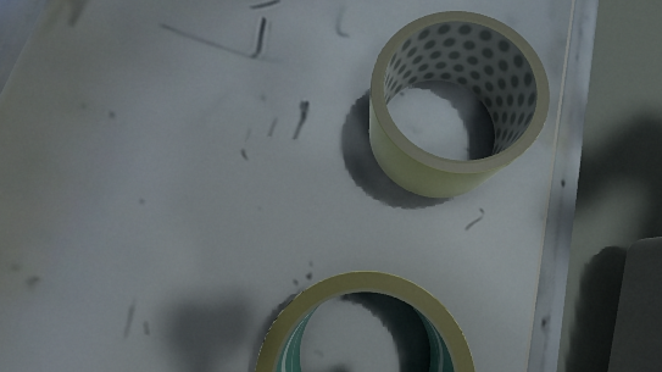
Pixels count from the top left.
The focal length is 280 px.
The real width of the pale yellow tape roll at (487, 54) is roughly 88 mm.
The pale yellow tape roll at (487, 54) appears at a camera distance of 157 mm.
